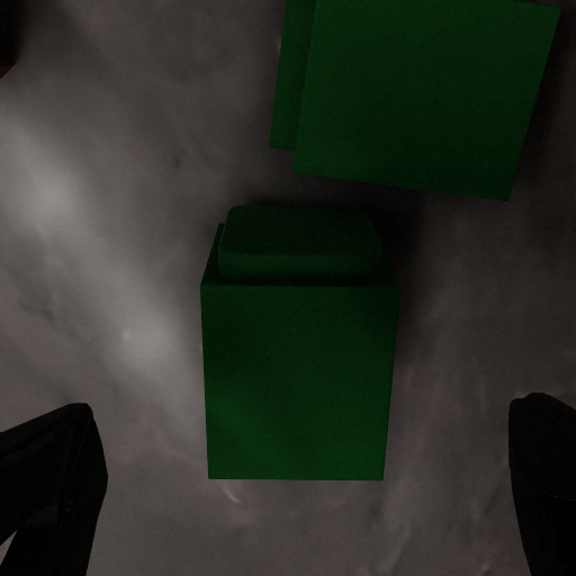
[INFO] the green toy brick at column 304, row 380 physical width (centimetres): 3.2
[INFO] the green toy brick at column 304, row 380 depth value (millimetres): 110
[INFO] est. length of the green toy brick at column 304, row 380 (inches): 2.0
